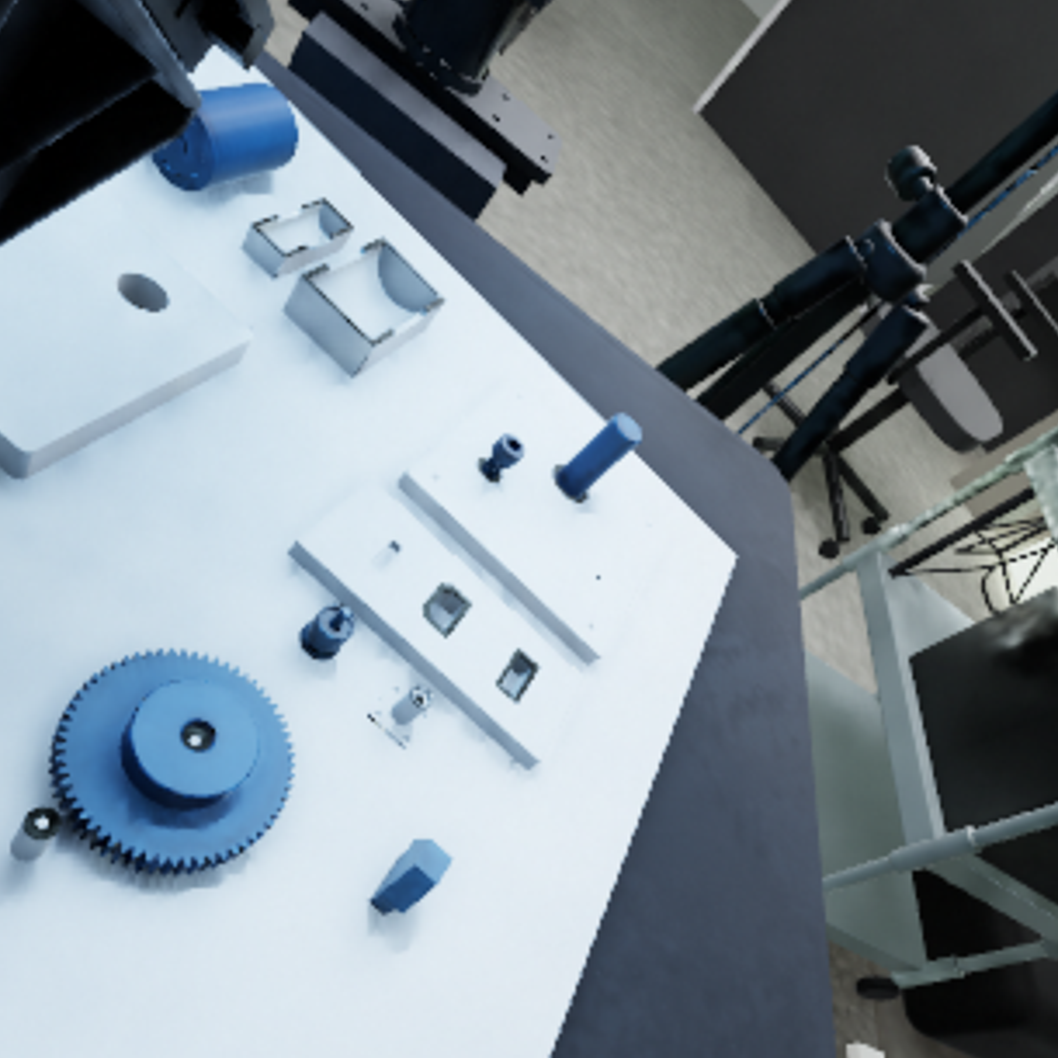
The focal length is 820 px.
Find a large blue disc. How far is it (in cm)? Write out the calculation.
Pixel: (105, 723)
Endpoints: (88, 680), (253, 844)
Apparent size = √((253 − 88)² + (844 − 680)²) = 233 px
Physical size ≈ 6.1 cm
Depth = focal length × physical size / apparent size = 820 × 6.1 / 233 = 21.5 cm
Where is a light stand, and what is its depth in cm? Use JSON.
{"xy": [820, 289], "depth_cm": 52.4}
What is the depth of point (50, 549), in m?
0.236
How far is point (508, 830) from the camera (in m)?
0.285
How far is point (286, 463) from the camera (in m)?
0.304
